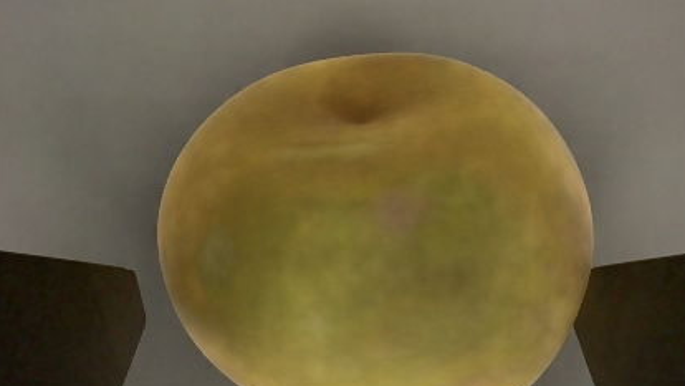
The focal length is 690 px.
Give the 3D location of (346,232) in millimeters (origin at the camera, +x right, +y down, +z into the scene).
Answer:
(1, 5, 89)

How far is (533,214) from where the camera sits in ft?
0.307

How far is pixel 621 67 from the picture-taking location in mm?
151

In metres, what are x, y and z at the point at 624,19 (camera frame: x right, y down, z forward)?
(0.062, -0.038, 0.150)

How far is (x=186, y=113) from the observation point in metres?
0.156

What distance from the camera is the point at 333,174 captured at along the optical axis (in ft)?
0.306

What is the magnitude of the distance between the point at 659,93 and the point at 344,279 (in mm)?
100

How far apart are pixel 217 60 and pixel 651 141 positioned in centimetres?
9.8

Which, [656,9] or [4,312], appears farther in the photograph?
[656,9]

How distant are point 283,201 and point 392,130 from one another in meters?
0.019

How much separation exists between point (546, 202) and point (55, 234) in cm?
11.6

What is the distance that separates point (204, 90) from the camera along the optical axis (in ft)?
0.510

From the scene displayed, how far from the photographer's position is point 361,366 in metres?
0.092

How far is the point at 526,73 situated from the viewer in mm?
152

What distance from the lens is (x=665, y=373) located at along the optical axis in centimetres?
8.3

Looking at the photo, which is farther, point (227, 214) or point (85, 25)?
point (85, 25)

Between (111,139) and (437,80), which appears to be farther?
(111,139)

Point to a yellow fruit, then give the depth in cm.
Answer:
[462, 269], 8.9 cm
